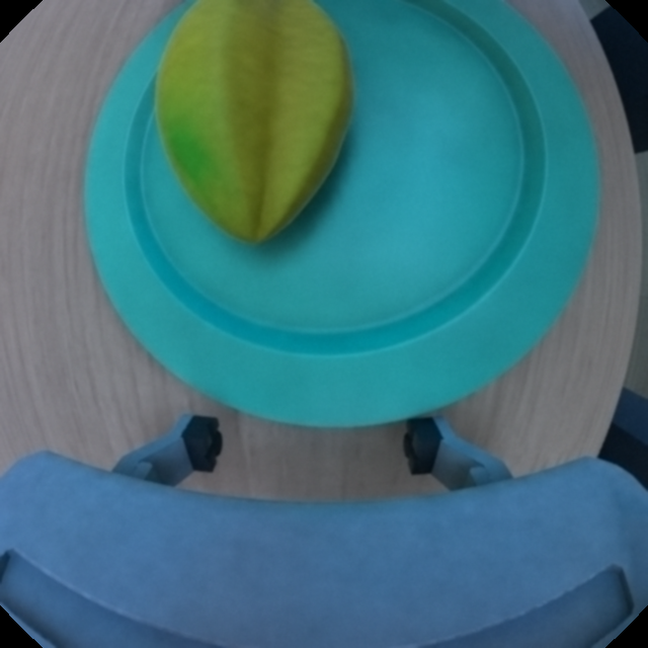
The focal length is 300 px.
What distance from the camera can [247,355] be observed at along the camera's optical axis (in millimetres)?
113

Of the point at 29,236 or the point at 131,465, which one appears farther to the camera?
the point at 29,236

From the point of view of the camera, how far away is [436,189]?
0.098 meters

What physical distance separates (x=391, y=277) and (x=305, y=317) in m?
0.036

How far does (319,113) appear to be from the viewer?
2.52 inches

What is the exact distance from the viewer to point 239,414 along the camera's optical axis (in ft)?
0.463

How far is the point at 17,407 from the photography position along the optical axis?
14.3cm

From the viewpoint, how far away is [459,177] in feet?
0.313

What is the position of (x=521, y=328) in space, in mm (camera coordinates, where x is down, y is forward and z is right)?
(2, 95, 75)

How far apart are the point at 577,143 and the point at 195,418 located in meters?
0.196

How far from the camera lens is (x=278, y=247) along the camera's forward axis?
111 millimetres

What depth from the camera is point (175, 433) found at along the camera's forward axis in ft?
0.311

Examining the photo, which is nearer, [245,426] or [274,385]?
[274,385]

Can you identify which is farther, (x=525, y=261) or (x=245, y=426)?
(x=245, y=426)

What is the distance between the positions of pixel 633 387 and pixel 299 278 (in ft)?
6.126

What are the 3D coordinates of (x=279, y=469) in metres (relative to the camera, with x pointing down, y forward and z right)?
(0.080, 0.148, -0.024)

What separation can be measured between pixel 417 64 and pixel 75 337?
8.86 inches
